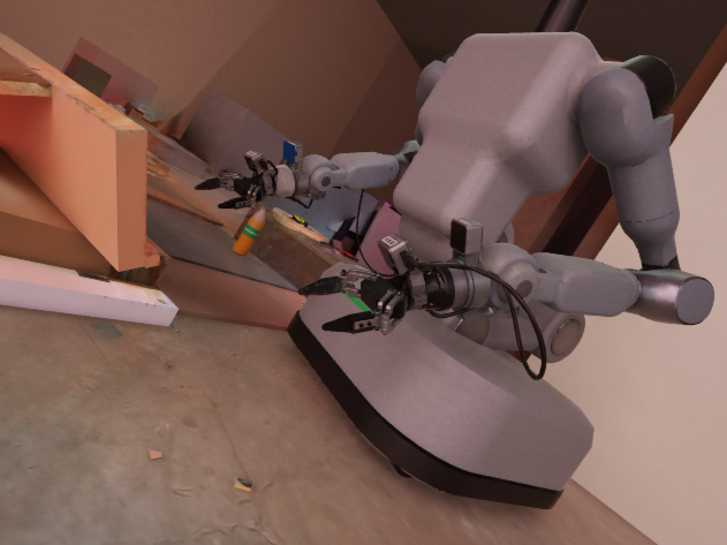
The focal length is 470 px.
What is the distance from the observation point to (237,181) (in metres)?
1.054

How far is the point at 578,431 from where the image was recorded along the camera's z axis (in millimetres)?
927

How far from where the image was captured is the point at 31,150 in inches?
31.60

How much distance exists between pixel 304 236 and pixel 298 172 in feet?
2.170

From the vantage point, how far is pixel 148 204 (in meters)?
1.583

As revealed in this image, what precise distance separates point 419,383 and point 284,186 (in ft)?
1.863

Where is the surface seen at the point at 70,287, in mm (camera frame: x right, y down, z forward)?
(-430, 22, 690)

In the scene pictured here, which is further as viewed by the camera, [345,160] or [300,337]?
[345,160]

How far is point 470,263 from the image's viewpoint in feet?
2.067

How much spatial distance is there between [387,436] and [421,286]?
0.296 metres

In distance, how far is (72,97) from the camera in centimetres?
64.2

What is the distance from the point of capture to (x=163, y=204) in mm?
1727

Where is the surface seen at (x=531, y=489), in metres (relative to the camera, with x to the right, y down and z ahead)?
(0.322, 0.415, 0.898)

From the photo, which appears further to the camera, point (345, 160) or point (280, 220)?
point (280, 220)

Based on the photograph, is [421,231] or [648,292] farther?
[421,231]

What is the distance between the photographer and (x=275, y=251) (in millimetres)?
1802

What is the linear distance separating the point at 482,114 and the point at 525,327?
490mm
